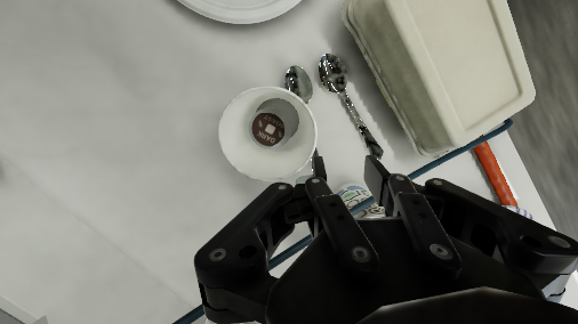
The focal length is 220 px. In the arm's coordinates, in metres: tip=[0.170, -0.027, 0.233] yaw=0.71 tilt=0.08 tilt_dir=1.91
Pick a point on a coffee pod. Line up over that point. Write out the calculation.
Coffee pod: pixel (271, 121)
Where the gripper would land: (320, 131)
Error right in the picture ≈ -0.065 m
Error up in the picture ≈ 0.023 m
Picture right, in the arm's axes = (cos(yaw), sin(yaw)) = (cos(0.71), sin(0.71)) = (0.758, 0.652)
Picture up, in the arm's axes = (-sin(yaw), cos(yaw)) = (-0.652, 0.758)
Move = error right × picture right + error up × picture up = -0.065 × (0.758, 0.652) + 0.023 × (-0.652, 0.758) = (-0.064, -0.025) m
Goal = tip + move = (0.170, -0.027) + (-0.064, -0.025) = (0.106, -0.052) m
Distance to move = √((-0.064)² + (-0.025)²) = 0.069 m
Lined up before the move (within 0.02 m)? 0.069 ≥ 0.02, so no
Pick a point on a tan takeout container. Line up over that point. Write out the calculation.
Tan takeout container: pixel (423, 6)
Where the gripper would land: (320, 131)
Error right in the picture ≈ 0.094 m
Error up in the picture ≈ 0.138 m
Picture right, in the arm's axes = (cos(yaw), sin(yaw)) = (cos(0.71), sin(0.71)) = (0.758, 0.652)
Picture up, in the arm's axes = (-sin(yaw), cos(yaw)) = (-0.652, 0.758)
Move = error right × picture right + error up × picture up = 0.094 × (0.758, 0.652) + 0.138 × (-0.652, 0.758) = (-0.019, 0.166) m
Goal = tip + move = (0.170, -0.027) + (-0.019, 0.166) = (0.151, 0.139) m
Distance to move = √((-0.019)² + 0.166²) = 0.167 m
Lined up before the move (within 0.02 m)? 0.167 ≥ 0.02, so no
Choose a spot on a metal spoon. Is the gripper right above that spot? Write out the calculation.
Metal spoon: pixel (335, 70)
Where the gripper would land: (320, 131)
Error right in the picture ≈ 0.018 m
Error up in the picture ≈ 0.084 m
Picture right, in the arm's axes = (cos(yaw), sin(yaw)) = (cos(0.71), sin(0.71)) = (0.758, 0.652)
Picture up, in the arm's axes = (-sin(yaw), cos(yaw)) = (-0.652, 0.758)
Move = error right × picture right + error up × picture up = 0.018 × (0.758, 0.652) + 0.084 × (-0.652, 0.758) = (-0.041, 0.075) m
Goal = tip + move = (0.170, -0.027) + (-0.041, 0.075) = (0.129, 0.048) m
Distance to move = √((-0.041)² + 0.075²) = 0.085 m
Lined up (within 0.02 m)? 0.085 ≥ 0.02, so no
